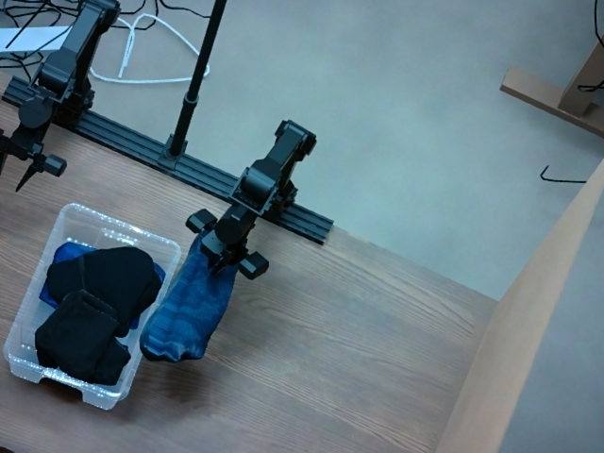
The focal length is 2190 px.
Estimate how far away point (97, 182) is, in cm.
491.4
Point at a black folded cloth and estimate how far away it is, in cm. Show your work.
Location: (90, 322)
Opposite edges: (47, 320), (105, 352)
Span in pixels = sqrt((105 - 47)**2 + (352 - 320)**2) = 66 px
Actual span ~ 14.0 cm
Distance from the camera = focal length * actual span / span in pixels = 2190 * 14.0 / 66 = 464.5 cm
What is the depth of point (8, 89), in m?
4.944
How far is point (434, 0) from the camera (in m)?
6.175
